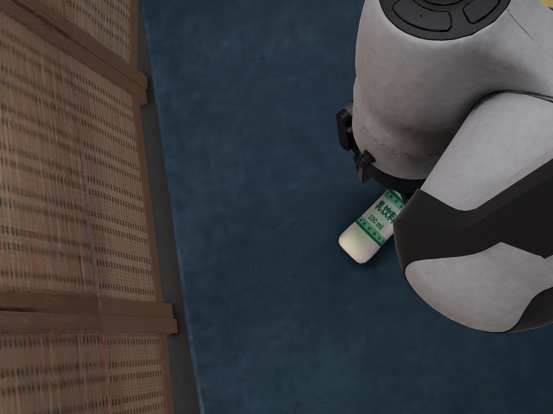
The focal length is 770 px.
Operator: Does the gap between the lens and pixel (440, 27) exceed 30in? Answer in JSON.
Robot: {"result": false}
Operator: What's the difference between how far pixel (399, 328) is and how far pixel (503, 237) is from the camera (inches)? Answer in JSON.
Robot: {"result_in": 16.9}
Operator: What distance separates pixel (73, 337) from the camera (inches)? Answer in JSON.
Robot: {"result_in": 47.3}
Operator: Which one is less deep in the scene, pixel (296, 225) or pixel (74, 394)? Answer in JSON.
Robot: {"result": "pixel (296, 225)"}
Operator: Camera-to-pixel (481, 391) range (inches)? Answer in JSON.
Robot: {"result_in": 29.3}
Operator: Between pixel (503, 237) and pixel (74, 394), what's the distance (inches)? Answer in JSON.
Robot: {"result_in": 38.2}
